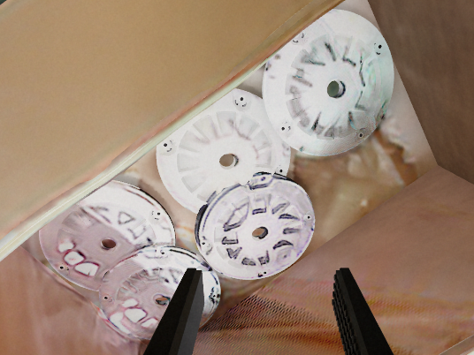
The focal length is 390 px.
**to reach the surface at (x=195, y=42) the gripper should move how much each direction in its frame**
Left by 3.5cm, up by 11.1cm, forward by 3.4cm.

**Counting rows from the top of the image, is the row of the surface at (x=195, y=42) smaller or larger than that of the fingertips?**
Smaller.

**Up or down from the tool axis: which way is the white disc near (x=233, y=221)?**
Down.

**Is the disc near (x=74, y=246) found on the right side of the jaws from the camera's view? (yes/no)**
No.

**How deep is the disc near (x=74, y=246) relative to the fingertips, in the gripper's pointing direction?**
Roughly 19.7cm.

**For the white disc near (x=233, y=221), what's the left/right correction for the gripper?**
Left by 3.7cm.

